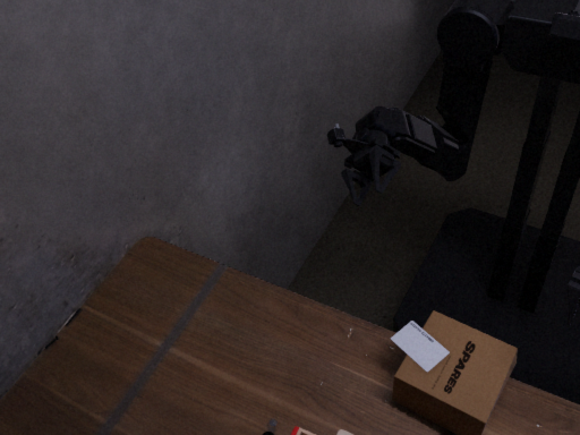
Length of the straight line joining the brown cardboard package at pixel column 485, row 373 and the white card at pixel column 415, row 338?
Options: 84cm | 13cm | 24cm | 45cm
13cm

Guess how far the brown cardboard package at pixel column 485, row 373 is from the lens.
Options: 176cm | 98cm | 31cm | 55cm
98cm

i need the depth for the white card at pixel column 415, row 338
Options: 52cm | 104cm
104cm

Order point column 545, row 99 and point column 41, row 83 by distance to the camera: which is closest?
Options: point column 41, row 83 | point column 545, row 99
point column 41, row 83

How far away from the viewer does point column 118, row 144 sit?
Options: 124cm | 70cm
124cm

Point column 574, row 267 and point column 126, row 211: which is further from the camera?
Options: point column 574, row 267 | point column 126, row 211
point column 574, row 267

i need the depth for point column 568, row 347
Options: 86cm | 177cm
177cm

